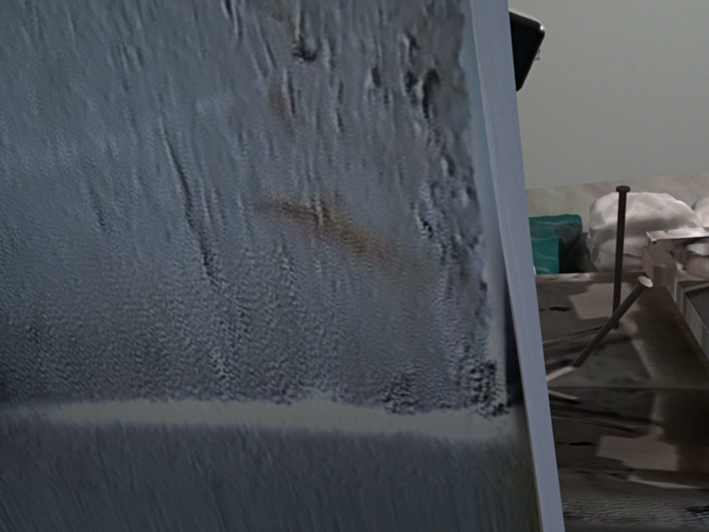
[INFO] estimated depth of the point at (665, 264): 247 mm
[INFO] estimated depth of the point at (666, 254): 254 mm
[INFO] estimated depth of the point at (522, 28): 194 mm
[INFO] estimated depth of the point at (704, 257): 241 mm
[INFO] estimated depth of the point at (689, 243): 263 mm
